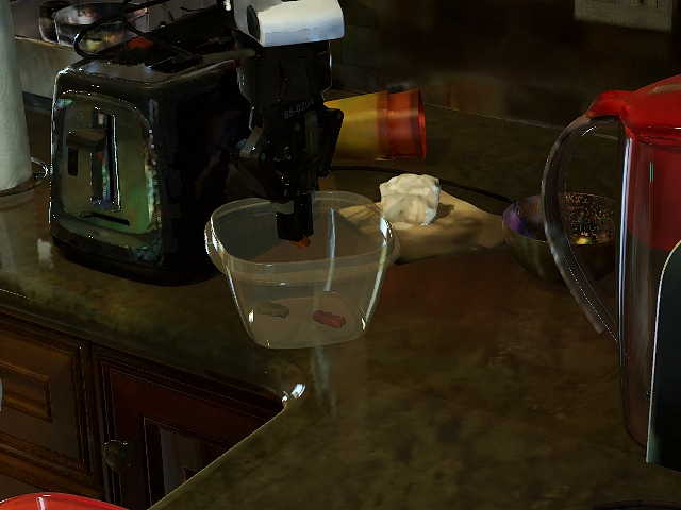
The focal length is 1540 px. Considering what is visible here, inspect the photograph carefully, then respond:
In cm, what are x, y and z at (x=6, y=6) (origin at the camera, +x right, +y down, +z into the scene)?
(-33.7, -25.1, 155.9)

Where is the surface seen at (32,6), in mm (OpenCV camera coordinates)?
(-376, -303, 1882)

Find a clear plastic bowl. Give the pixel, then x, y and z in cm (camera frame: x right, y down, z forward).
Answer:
(310, 310), at (-2.5, 4.5, 125.3)

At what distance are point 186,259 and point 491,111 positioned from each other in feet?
1.83

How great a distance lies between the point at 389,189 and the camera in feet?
5.04

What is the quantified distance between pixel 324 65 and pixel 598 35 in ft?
1.92

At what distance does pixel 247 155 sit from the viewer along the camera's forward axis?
119.6 cm

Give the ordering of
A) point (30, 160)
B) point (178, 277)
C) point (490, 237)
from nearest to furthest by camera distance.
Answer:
point (178, 277)
point (490, 237)
point (30, 160)

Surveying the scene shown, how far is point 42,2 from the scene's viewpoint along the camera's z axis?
74.55 inches

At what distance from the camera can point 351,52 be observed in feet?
6.21

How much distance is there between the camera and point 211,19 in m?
1.22

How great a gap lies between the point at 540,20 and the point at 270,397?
66.5 centimetres

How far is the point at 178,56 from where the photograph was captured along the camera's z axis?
122.4 centimetres

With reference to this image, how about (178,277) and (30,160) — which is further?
(30,160)

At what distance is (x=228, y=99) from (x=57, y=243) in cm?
21.8

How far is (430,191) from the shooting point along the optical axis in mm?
1518

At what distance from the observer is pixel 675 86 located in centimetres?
106.0

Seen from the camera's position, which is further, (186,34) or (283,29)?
(186,34)
